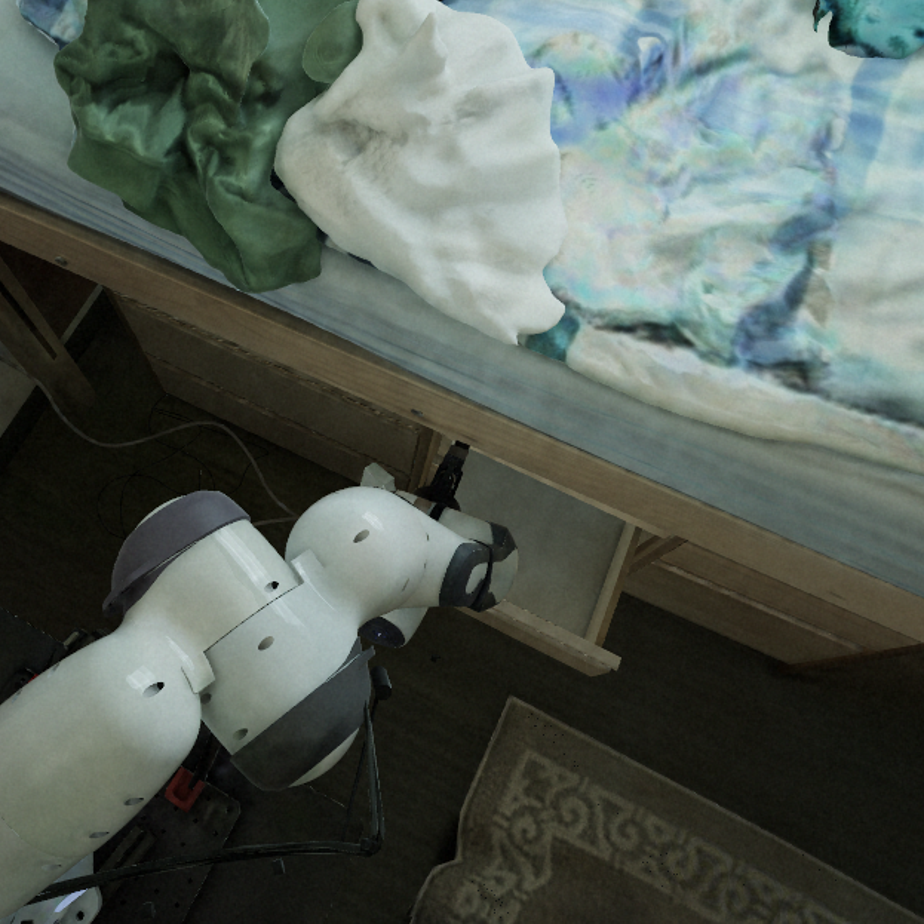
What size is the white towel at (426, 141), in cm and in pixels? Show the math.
True size ≈ 26.7 cm
Endpoints: (332, 85), (567, 224)
Size in pixels = √((567 - 332)² + (224 - 85)²) = 273 px
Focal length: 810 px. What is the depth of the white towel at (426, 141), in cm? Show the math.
Distance = focal length × true size / size in pixels = 810 × 26.7 / 273 = 79.2 cm
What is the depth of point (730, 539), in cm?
90.7
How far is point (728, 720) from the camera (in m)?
1.635
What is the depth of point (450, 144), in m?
0.762
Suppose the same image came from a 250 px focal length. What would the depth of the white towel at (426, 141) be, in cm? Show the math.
Distance = focal length × true size / size in pixels = 250 × 26.7 / 273 = 24.5 cm
